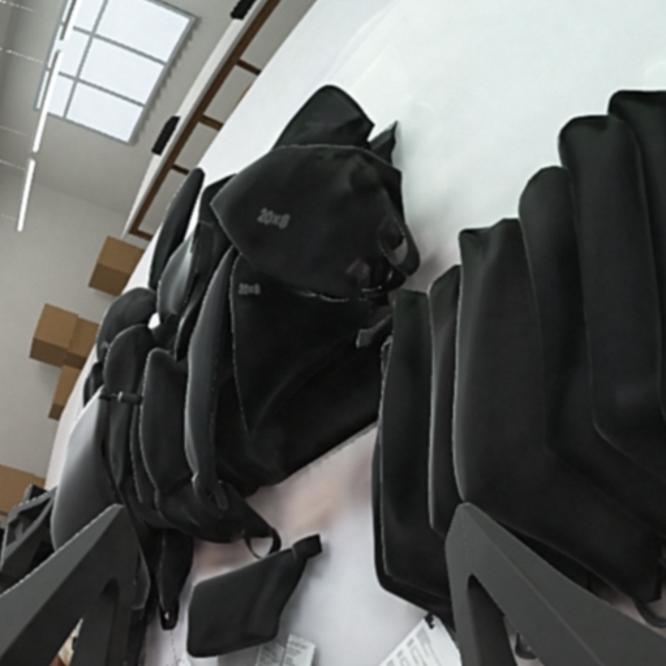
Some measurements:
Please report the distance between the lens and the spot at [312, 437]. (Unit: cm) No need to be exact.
41 centimetres
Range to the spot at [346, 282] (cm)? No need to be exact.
36 centimetres
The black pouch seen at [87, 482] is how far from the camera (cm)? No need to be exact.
27 centimetres
